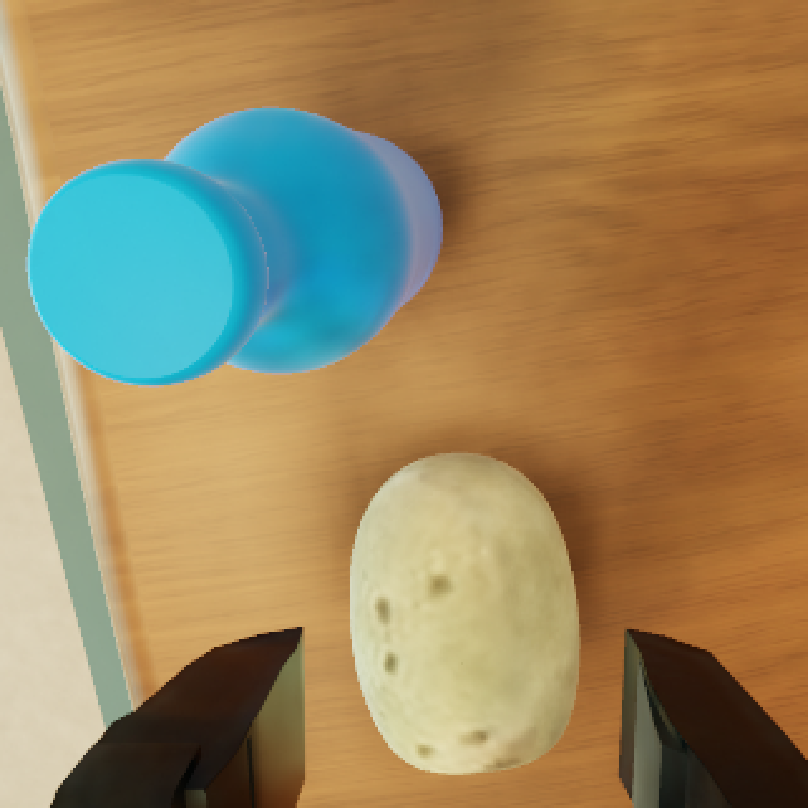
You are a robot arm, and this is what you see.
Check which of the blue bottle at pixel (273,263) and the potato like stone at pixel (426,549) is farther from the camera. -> the potato like stone
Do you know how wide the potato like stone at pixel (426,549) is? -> ~4 cm
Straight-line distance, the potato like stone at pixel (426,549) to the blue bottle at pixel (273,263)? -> ~8 cm
